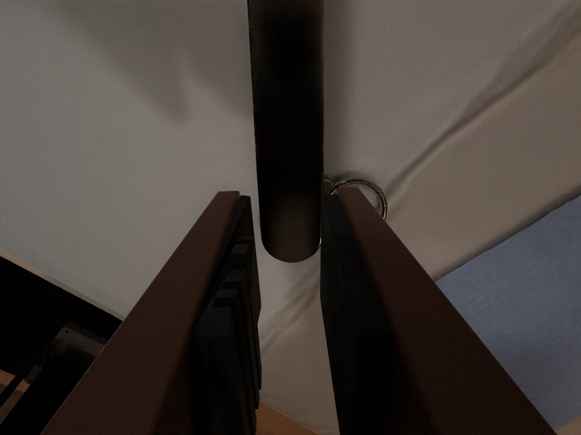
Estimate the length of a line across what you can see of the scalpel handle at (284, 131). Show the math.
Actual size: about 1.2 cm
Edge pixels: (254, 131), (323, 131)
Size in the image = 323 - 254 = 69 px
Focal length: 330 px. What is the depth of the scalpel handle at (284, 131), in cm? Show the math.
Depth = focal length * actual size / size in the image = 330 * 1.2 / 69 = 5.7 cm
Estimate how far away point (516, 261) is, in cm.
13.0
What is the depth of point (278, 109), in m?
0.055
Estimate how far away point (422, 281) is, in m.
0.036
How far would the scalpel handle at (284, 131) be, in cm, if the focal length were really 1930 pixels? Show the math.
Depth = focal length * actual size / size in the image = 1930 * 1.2 / 69 = 33.6 cm
